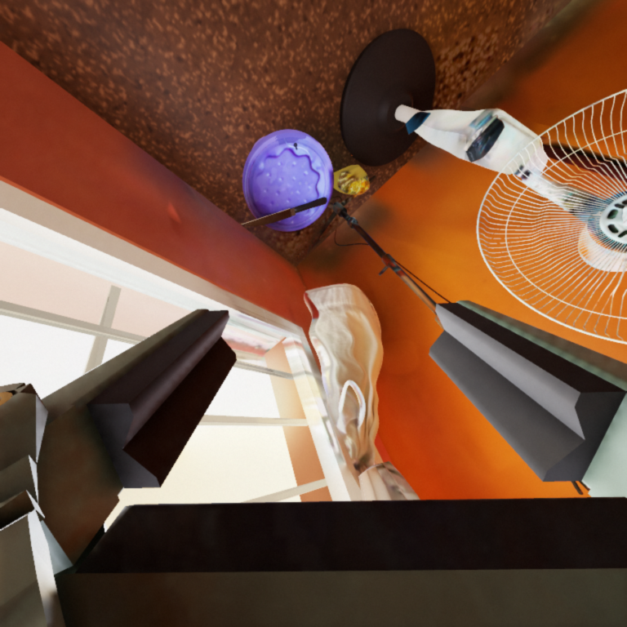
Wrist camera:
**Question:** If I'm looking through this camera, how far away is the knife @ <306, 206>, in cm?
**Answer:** 61.9 centimeters.

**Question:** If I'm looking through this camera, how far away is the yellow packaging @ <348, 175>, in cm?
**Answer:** 72.4 centimeters.

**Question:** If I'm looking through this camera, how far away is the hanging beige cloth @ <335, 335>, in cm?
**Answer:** 54.9 centimeters.

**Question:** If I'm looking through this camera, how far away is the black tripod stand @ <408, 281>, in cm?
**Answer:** 51.9 centimeters.

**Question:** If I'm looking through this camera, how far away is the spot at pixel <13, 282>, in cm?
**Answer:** 32.3 centimeters.

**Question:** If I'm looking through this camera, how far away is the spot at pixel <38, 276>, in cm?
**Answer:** 32.9 centimeters.

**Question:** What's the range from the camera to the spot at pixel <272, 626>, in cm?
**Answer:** 1.6 centimeters.

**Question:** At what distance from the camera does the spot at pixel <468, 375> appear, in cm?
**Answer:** 7.0 centimeters.

